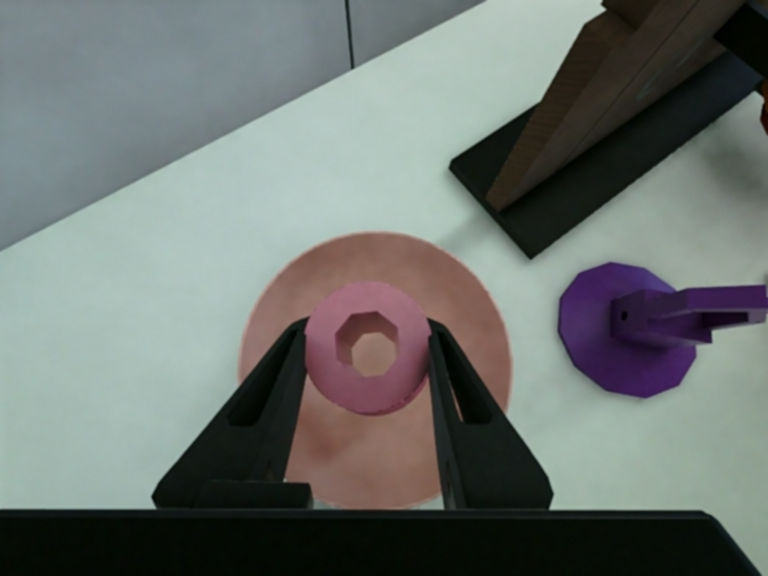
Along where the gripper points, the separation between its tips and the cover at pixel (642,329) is 3 inches.
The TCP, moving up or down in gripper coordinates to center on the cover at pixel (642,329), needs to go 2 inches down.
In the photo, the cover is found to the right of the gripper.
